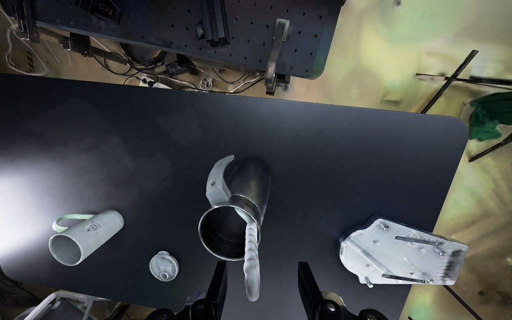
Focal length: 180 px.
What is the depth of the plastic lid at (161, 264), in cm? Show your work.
Real size ≈ 8.7 cm
Edge pixels: (154, 256), (174, 277)
Size in the image = √((174 - 154)² + (277 - 256)²) = 29 px
Depth = focal length × real size / size in the image = 180 × 8.7 / 29 = 54.0 cm
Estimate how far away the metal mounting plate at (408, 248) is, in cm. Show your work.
Real size ≈ 29.2 cm
Edge pixels: (339, 239), (456, 277)
Size in the image = √((456 - 339)² + (277 - 239)²) = 123 px
Depth = focal length × real size / size in the image = 180 × 29.2 / 123 = 42.7 cm
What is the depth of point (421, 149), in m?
0.41
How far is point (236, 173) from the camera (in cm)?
35.3
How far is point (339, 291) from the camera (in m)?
0.52
